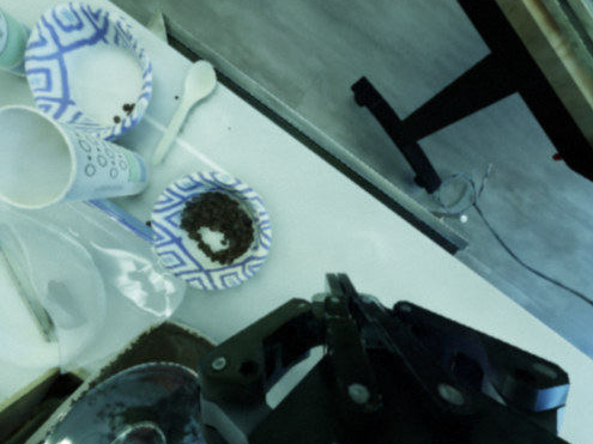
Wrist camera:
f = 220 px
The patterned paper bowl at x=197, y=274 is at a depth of 0.287m.
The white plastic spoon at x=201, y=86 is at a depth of 0.283m.
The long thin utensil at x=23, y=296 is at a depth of 0.310m.
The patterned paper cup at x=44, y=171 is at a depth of 0.234m.
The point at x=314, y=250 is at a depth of 0.308m.
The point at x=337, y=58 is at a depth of 1.066m.
